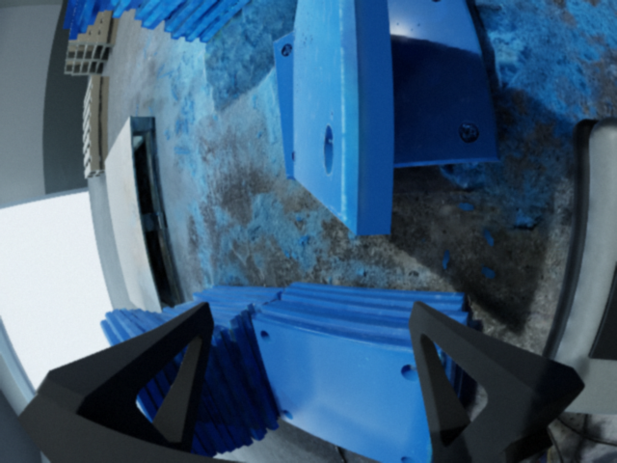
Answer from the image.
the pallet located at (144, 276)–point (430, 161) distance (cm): 173.2
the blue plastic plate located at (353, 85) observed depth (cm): 14.2
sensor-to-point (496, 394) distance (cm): 5.0
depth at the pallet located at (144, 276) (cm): 154.0
